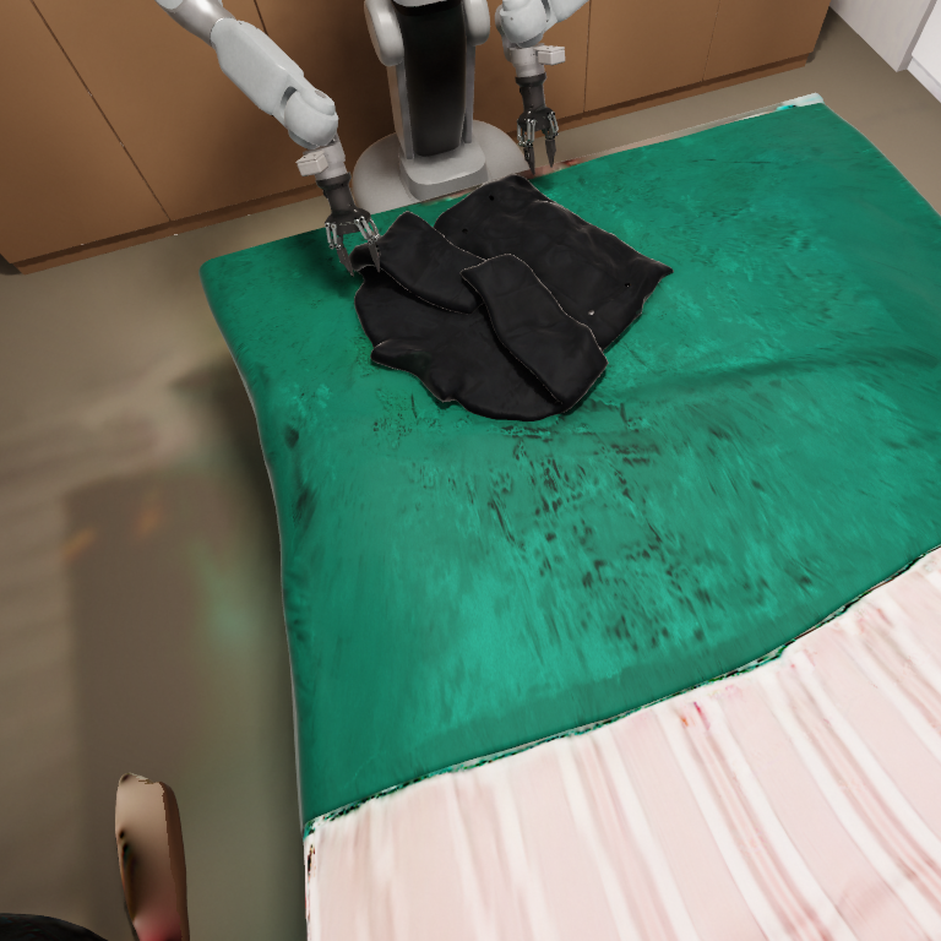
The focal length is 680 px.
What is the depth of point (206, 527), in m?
1.837
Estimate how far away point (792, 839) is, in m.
1.041
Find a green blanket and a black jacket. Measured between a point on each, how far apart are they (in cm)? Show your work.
Green blanket: at (471, 574), depth ~ 122.9 cm
Black jacket: at (471, 328), depth ~ 146.3 cm
Gap in the image plane ~ 49.4 cm
Depth gap = 146.3 - 122.9 = 23.4 cm
Total distance = sqrt(gap in the image plane**2 + depth gap**2) = sqrt(49.4**2 + 23.4**2) = 54.7 cm
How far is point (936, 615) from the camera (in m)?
1.192
